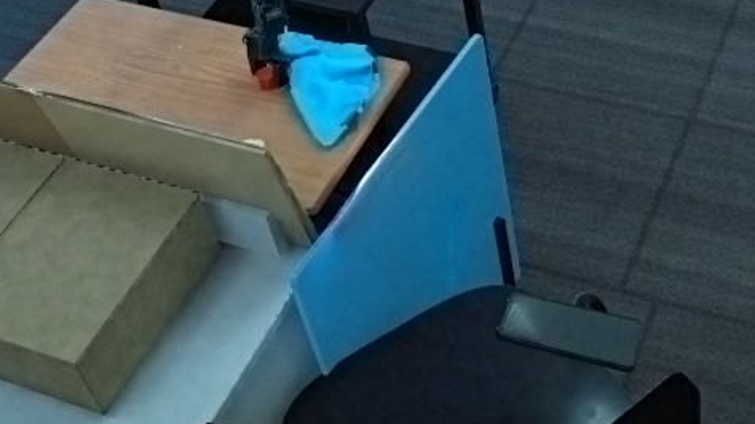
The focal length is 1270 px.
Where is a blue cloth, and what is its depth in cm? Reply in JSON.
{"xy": [340, 80], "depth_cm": 208.2}
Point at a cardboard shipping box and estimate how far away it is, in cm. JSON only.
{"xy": [21, 311], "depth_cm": 179.7}
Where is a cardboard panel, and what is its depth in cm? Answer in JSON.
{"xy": [256, 176], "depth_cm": 185.9}
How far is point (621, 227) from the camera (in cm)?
272.3
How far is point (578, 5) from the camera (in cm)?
325.7
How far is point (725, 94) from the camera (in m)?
2.981
